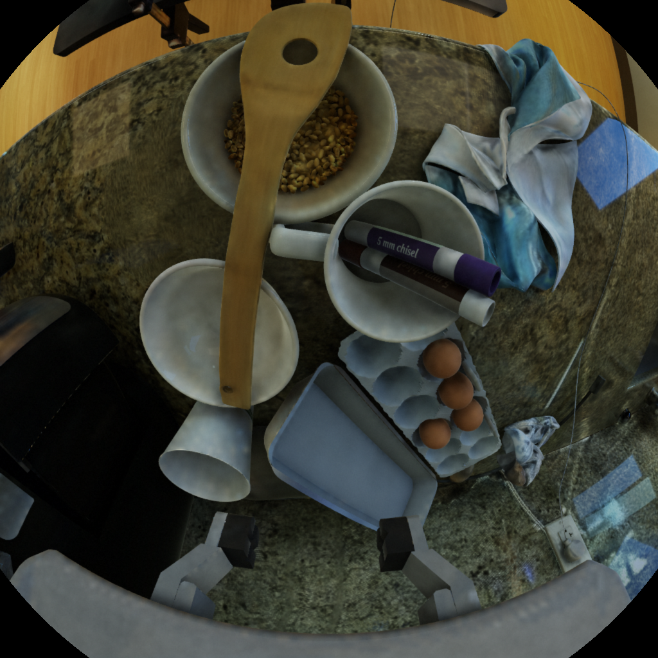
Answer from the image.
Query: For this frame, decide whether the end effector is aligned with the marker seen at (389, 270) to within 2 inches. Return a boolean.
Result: False
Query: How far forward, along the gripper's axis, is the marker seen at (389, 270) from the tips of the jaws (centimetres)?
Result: Approximately 11.9 centimetres.
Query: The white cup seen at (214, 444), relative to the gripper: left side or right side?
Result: Left.
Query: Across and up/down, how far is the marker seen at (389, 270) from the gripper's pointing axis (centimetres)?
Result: The in-plane displacement from the gripper axis to the marker seen at (389, 270) amounts to 4.5 centimetres to the right and 8.1 centimetres up.
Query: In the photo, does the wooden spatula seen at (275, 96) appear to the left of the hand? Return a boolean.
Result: True
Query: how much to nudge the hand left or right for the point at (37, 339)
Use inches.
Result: About 8.7 inches to the left, I think.
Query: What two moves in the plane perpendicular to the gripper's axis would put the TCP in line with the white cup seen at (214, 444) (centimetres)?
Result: Aligning the claw with the white cup seen at (214, 444) in the end effector's frame takes 8.9 centimetres to the left and 5.3 centimetres down.
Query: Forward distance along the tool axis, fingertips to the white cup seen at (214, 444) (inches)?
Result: 4.0 inches forward.
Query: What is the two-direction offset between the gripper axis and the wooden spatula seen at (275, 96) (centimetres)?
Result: It's 2.5 centimetres to the left and 18.7 centimetres up.
